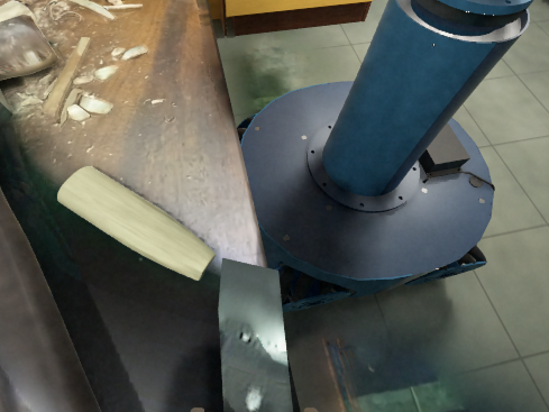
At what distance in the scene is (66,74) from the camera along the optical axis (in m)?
0.198

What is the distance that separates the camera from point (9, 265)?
0.124 meters

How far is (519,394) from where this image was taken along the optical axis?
826mm

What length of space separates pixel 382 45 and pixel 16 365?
1.568 ft

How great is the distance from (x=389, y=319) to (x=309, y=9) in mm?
1206

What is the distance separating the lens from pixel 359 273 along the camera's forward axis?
61.7 cm

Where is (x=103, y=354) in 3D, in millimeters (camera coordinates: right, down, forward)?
(-76, 65, 137)

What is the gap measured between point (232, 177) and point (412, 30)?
0.329 metres

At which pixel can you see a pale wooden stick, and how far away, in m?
(121, 216), 0.154 m

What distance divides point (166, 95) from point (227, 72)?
1.103 meters

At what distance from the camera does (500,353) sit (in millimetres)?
860

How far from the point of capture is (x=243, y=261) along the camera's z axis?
16.0 cm

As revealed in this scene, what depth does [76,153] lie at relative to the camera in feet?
0.581

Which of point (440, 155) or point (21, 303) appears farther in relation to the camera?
point (440, 155)

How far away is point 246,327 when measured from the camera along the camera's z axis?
0.360 feet

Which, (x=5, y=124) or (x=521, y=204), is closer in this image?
(x=5, y=124)

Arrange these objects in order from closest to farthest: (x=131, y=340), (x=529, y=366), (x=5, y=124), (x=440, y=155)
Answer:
(x=131, y=340) < (x=5, y=124) < (x=440, y=155) < (x=529, y=366)

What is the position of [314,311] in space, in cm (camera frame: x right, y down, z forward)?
(9.9, 27.2, 85.5)
